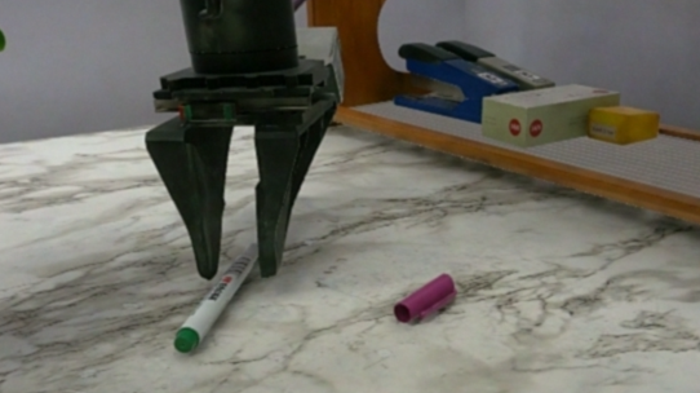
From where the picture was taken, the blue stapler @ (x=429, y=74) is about 29.0 inches away.
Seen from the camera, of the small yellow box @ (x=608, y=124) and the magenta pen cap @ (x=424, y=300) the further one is the small yellow box.
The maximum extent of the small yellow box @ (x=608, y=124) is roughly 2.3 inches.
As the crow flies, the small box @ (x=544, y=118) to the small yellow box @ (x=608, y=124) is 2.1 inches.
